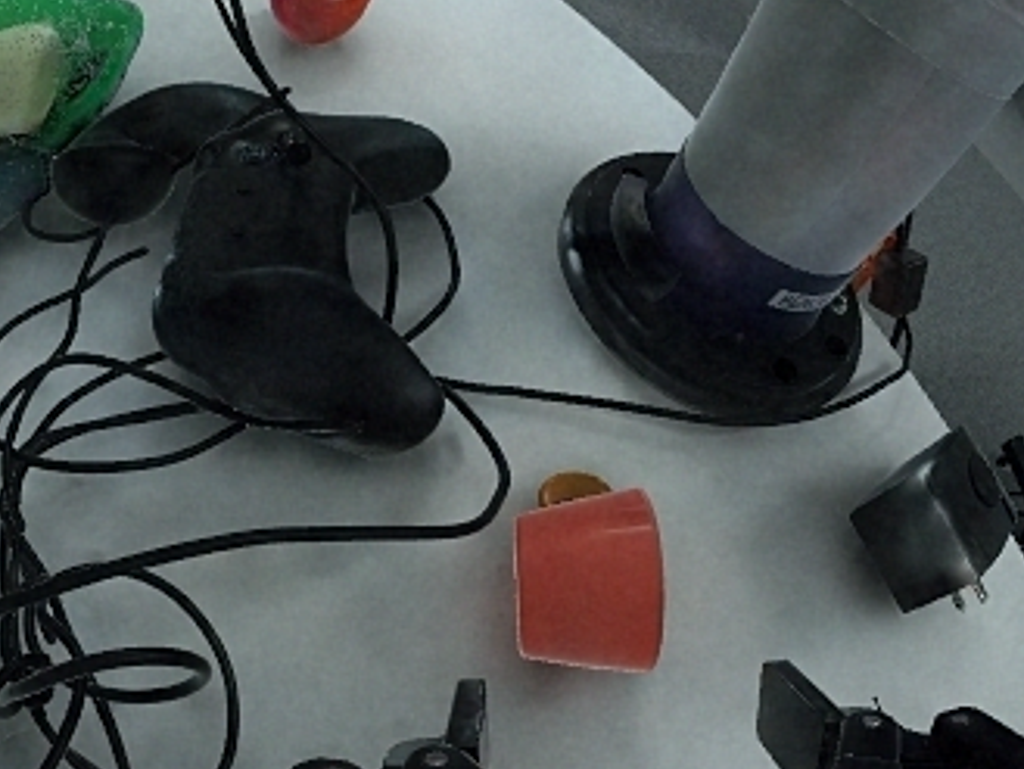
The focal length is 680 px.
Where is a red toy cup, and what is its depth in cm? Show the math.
Pixel: (574, 614)
Edges: (514, 571), (662, 571)
Apparent span = 662 - 514 = 148 px
Physical span ~ 4.1 cm
Distance = focal length * physical span / apparent span = 680 * 4.1 / 148 = 18.8 cm
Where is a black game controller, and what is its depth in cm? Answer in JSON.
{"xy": [216, 294], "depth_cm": 20.1}
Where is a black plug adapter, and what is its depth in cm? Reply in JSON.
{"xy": [922, 555], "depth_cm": 22.8}
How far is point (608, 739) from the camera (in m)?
0.217
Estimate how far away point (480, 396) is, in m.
0.261
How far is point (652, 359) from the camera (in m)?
0.267
